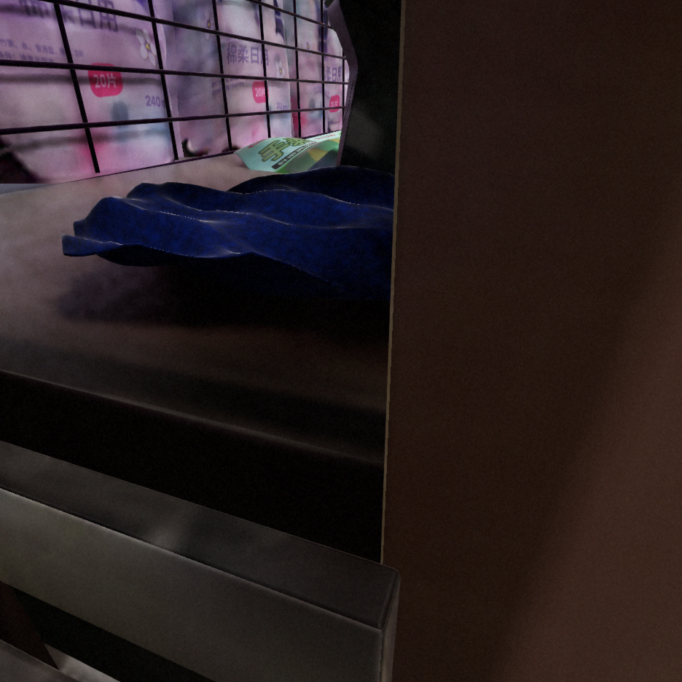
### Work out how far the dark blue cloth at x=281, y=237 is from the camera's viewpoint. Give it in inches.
4.4 inches

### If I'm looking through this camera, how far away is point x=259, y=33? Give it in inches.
20.6 inches

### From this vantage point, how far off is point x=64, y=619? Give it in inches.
6.2 inches

